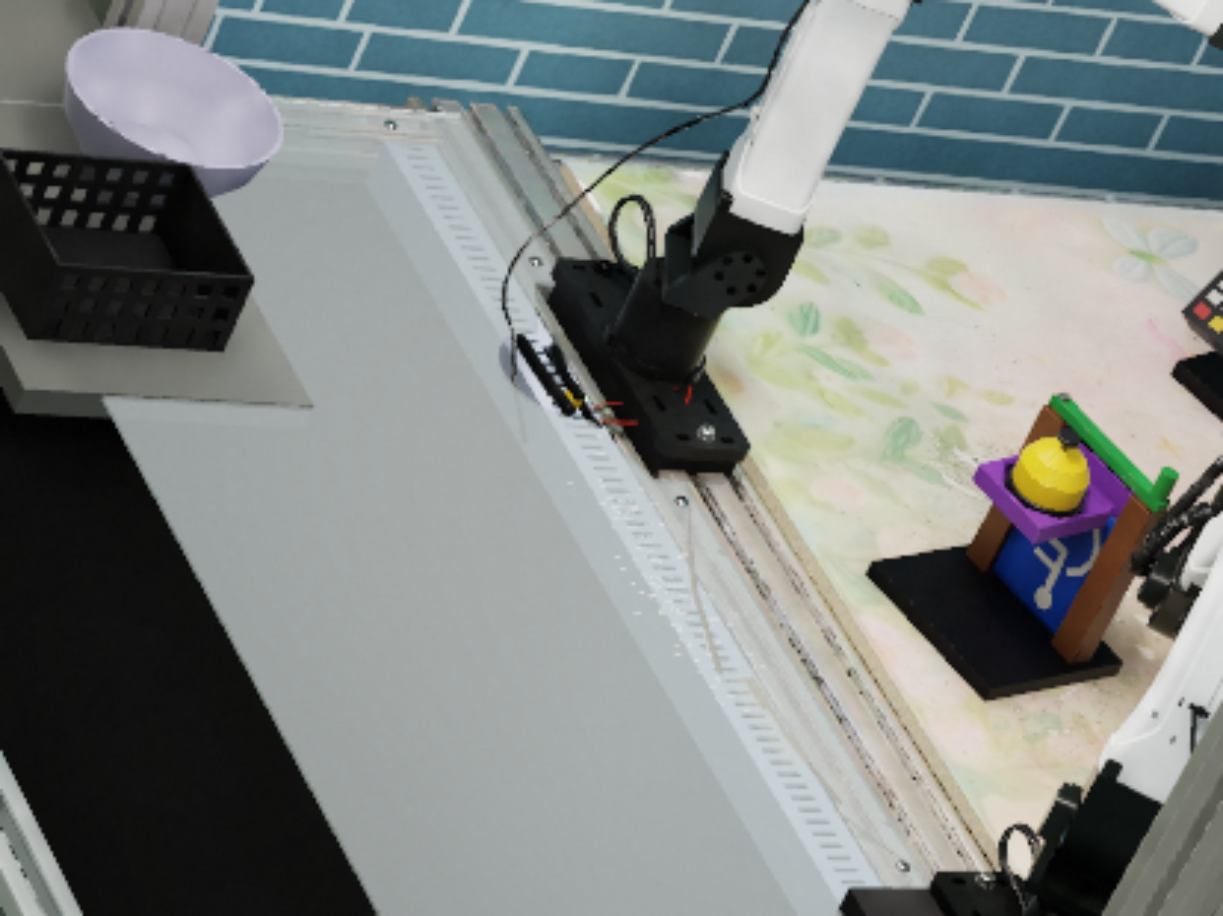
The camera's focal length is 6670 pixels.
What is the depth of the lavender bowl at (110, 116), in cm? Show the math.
Real span: about 14.8 cm
Opposite edges: (65, 73), (280, 146)
Apparent span = sqrt((280 - 65)^2 + (146 - 73)^2) = 227 px
Distance = focal length * real span / apparent span = 6670 * 14.8 / 227 = 434.9 cm
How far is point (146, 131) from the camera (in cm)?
444.3
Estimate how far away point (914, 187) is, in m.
4.86
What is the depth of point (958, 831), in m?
4.23
